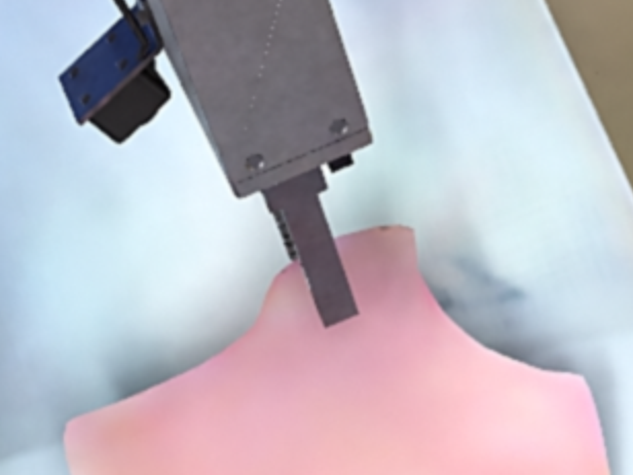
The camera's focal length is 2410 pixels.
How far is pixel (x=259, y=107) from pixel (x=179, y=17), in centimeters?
Close to 3.9 cm.
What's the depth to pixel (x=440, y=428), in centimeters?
It's 83.5 cm away.
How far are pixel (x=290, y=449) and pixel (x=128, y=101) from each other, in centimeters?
Looks like 15.8 cm.
